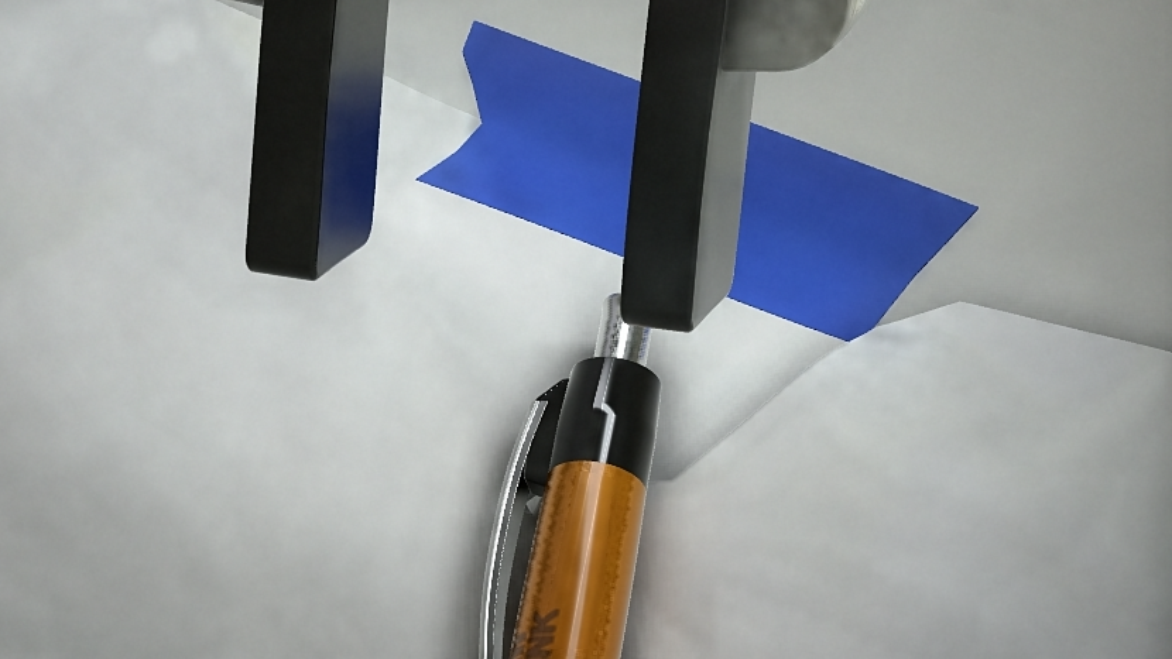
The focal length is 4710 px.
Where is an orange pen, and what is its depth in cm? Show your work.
Pixel: (603, 515)
Endpoints: (529, 556), (634, 573)
Span in the image = √((634 − 529)² + (573 − 556)²) = 106 px
True span ≈ 1.2 cm
Distance = focal length × true span / span in the image = 4710 × 1.2 / 106 = 53.3 cm
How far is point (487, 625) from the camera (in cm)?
52.9
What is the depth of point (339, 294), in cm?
56.1
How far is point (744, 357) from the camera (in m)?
0.555
